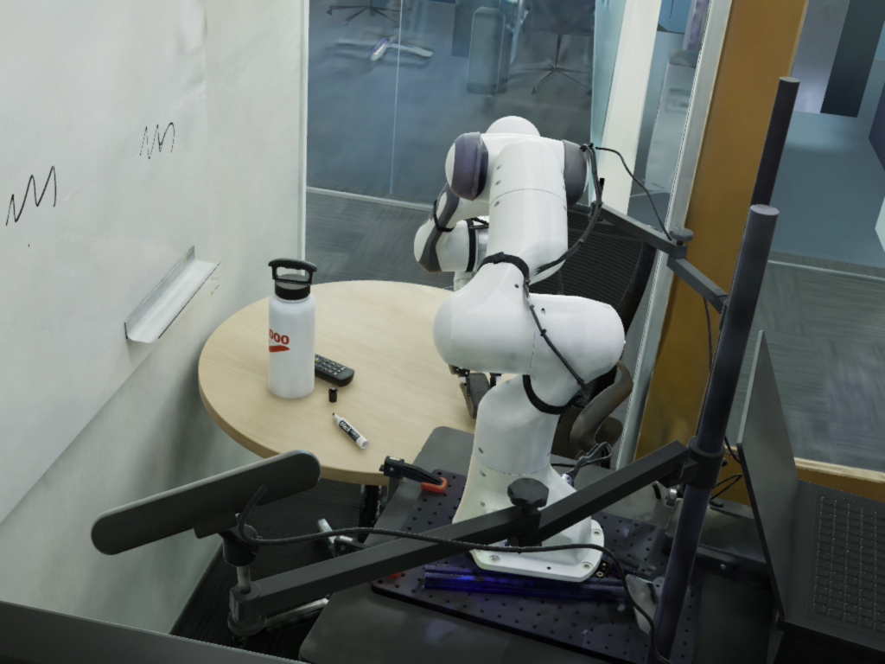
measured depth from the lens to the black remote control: 213 centimeters.
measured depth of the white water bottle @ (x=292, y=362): 204 centimeters.
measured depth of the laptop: 150 centimeters.
